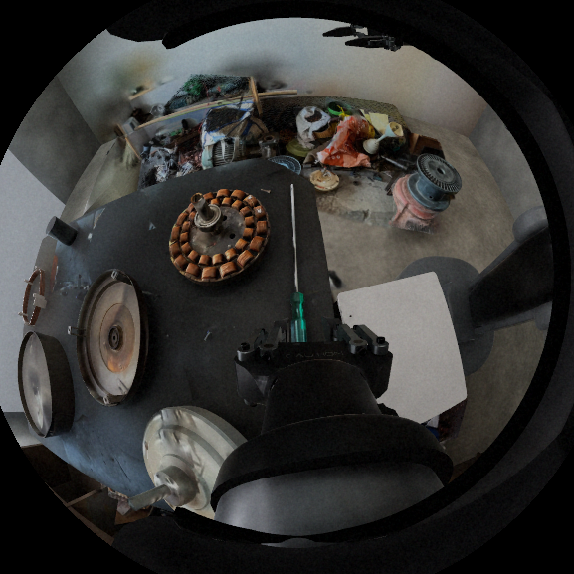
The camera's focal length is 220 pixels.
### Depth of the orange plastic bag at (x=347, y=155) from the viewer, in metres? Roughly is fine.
1.16

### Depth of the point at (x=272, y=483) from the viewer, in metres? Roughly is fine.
0.03

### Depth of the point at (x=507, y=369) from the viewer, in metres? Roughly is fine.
0.83

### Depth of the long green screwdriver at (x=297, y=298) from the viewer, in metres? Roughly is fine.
0.27

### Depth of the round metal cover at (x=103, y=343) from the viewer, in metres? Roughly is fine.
0.27

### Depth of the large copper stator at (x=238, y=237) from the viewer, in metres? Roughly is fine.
0.27

